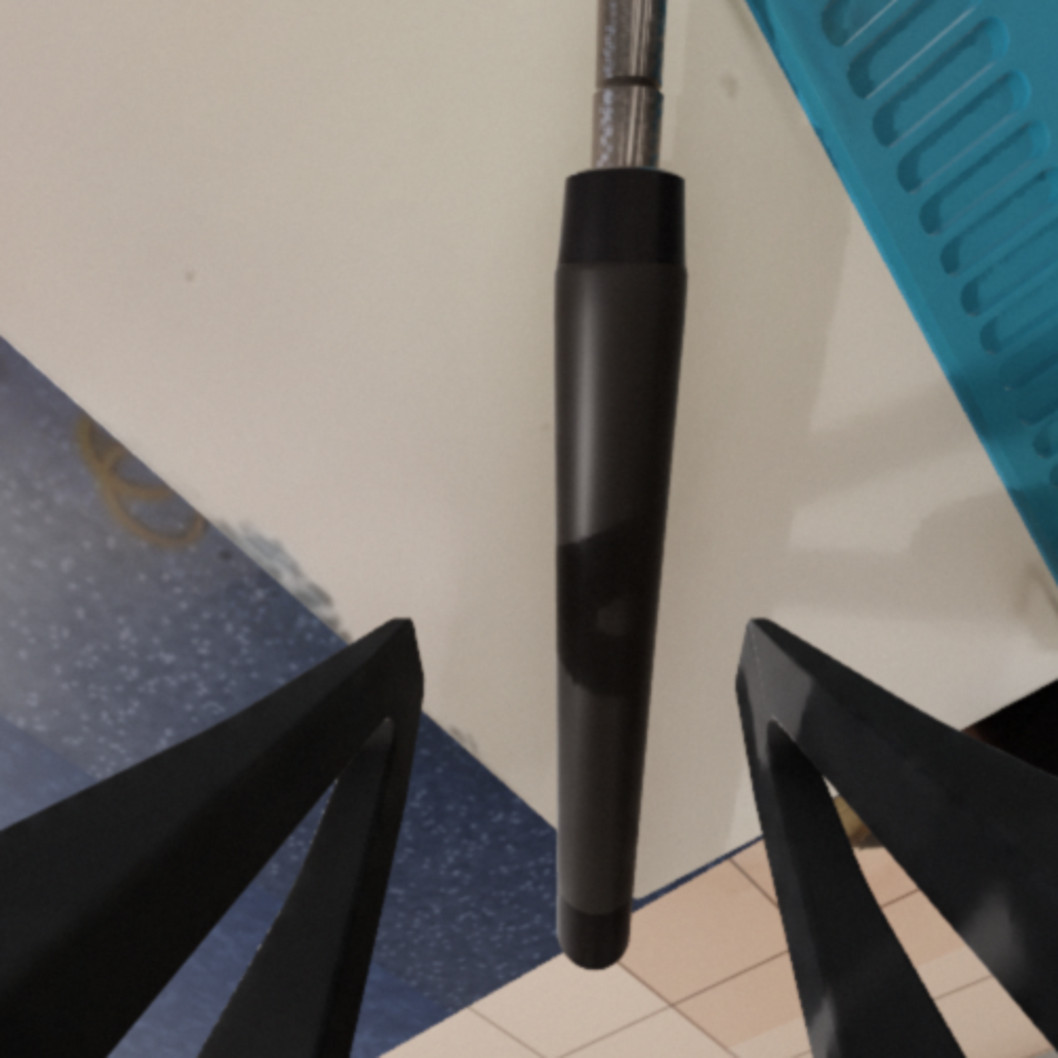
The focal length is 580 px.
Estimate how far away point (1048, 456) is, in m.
0.091
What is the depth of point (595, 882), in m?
0.113
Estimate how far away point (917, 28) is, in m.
0.071
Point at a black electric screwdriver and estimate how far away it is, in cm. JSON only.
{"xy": [637, 245], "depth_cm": 6.8}
